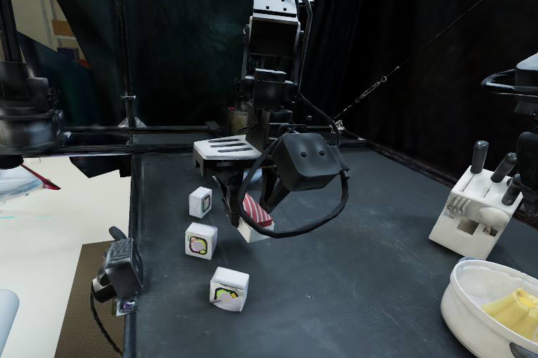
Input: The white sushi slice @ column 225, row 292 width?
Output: about 0.042 m
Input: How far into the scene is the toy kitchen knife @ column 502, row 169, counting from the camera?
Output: about 0.360 m
